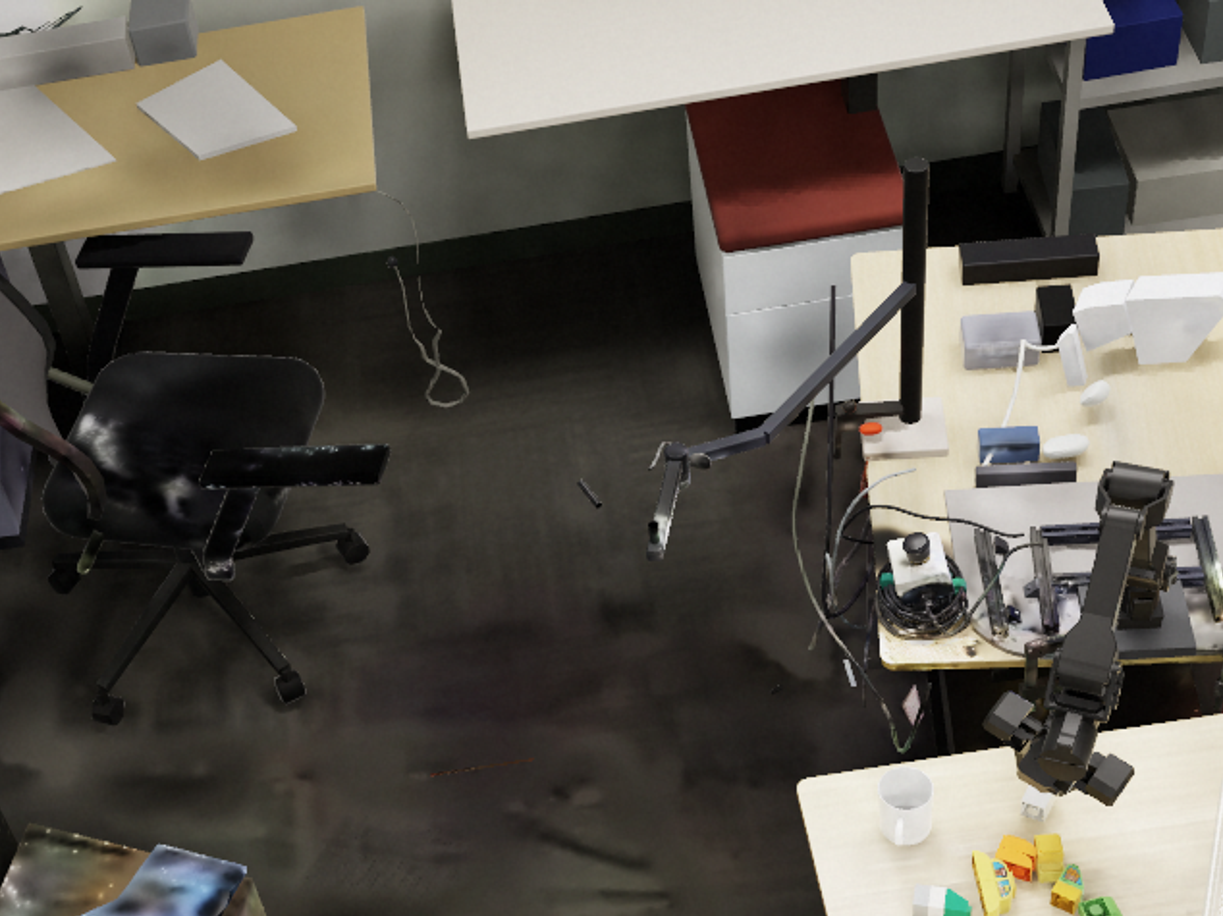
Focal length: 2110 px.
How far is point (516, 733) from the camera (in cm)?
411.1
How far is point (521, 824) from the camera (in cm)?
396.5
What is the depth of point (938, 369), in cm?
341.2
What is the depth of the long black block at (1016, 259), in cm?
335.2
